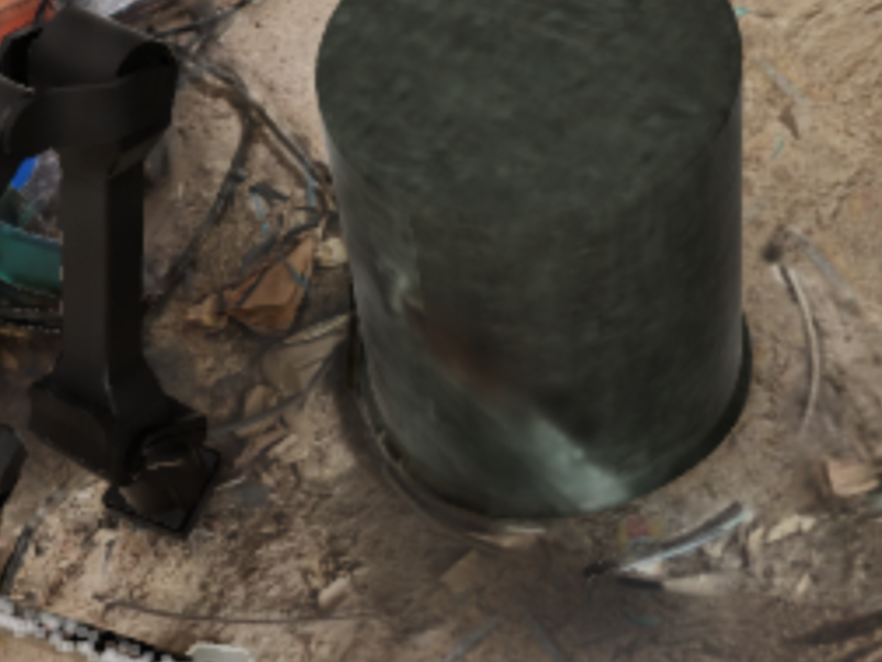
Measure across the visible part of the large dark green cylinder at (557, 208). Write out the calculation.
Real span: about 24.3 cm
Opposite edges: (343, 241), (741, 180)
Span in pixels = sqrt((741 - 343)^2 + (241 - 180)^2) = 403 px
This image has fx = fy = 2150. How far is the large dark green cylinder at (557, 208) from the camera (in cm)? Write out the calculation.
Depth = focal length * real span / span in pixels = 2150 * 24.3 / 403 = 129.6 cm
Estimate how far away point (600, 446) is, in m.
1.371
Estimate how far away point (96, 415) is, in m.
1.323
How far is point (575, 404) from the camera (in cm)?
133.6
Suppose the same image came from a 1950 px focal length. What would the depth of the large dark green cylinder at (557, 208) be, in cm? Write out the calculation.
Depth = focal length * real span / span in pixels = 1950 * 24.3 / 403 = 117.6 cm
